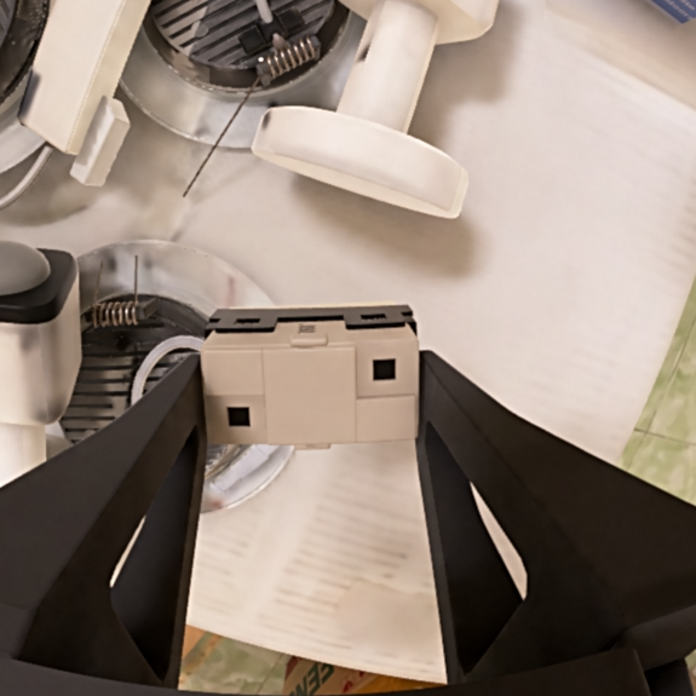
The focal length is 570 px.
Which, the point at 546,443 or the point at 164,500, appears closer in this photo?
the point at 546,443

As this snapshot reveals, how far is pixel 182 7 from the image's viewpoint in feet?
0.523

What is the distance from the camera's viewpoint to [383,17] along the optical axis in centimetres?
15.0

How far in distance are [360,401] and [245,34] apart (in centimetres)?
13.0

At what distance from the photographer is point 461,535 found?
9.9cm

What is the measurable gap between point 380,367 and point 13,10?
15.0cm

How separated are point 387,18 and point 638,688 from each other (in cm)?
16.9

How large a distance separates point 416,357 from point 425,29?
0.353 feet

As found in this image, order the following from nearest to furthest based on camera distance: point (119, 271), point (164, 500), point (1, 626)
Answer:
1. point (1, 626)
2. point (164, 500)
3. point (119, 271)

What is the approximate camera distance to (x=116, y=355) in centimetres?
19.2

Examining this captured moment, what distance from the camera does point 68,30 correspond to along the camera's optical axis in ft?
0.430

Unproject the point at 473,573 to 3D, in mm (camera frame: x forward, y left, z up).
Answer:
(96, -23, -41)

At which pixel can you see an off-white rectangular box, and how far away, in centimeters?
(331, 366), 10.3 centimeters

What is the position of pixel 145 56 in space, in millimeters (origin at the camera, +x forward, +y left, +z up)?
(181, 75, 106)

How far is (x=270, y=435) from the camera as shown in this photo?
0.106m

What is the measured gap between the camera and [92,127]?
14.8cm

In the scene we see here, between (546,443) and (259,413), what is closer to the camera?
(546,443)

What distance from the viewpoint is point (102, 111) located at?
5.77 inches
